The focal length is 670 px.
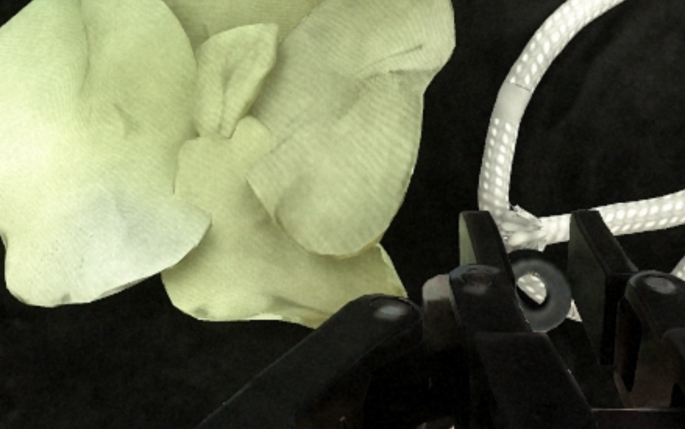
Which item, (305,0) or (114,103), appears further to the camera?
(305,0)

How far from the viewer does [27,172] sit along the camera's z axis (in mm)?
248

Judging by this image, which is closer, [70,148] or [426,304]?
[426,304]

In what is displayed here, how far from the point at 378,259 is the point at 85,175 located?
11.0cm

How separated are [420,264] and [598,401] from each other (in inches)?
3.80

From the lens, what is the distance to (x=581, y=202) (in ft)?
0.955

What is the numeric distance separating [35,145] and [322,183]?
0.347 ft

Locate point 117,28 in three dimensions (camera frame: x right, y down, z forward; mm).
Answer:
(-78, -65, 238)

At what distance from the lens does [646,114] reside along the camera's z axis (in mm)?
291

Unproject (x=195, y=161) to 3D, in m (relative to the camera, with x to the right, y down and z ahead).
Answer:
(-0.053, -0.020, 0.249)

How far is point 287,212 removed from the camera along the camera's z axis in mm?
233

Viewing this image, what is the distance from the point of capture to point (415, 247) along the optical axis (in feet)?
0.954

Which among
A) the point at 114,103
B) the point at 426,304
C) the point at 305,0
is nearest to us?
the point at 426,304

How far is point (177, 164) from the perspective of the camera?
250 millimetres

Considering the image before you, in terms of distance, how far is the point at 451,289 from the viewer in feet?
0.393

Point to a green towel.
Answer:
(258, 181)

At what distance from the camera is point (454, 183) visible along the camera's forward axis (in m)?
0.291

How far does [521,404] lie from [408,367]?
3.5 centimetres
